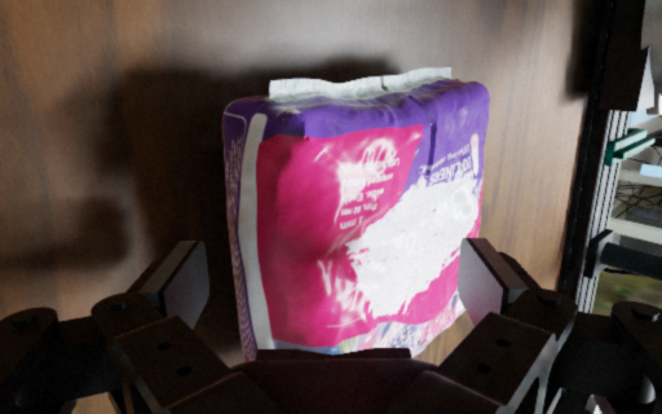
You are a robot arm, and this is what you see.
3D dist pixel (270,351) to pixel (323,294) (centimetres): 5.7
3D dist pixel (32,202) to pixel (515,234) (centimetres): 34.3
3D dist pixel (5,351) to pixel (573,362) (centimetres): 12.0
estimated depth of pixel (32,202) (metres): 0.137
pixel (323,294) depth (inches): 5.8
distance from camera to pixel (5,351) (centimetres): 8.8
